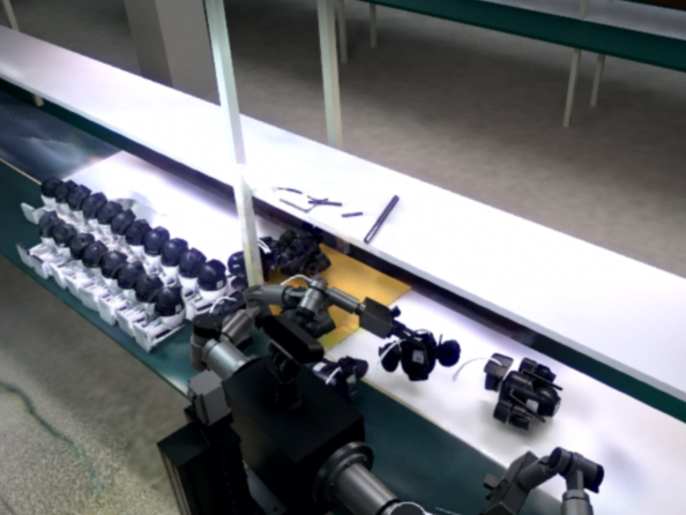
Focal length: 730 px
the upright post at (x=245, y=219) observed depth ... 2.21 meters
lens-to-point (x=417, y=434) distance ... 2.02 meters
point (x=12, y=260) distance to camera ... 2.80 meters
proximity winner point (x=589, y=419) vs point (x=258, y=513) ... point (x=258, y=513)
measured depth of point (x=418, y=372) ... 1.99 meters
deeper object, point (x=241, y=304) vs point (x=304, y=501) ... point (x=241, y=304)
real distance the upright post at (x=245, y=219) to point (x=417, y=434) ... 0.81 meters
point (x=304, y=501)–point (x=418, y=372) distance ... 0.59 meters
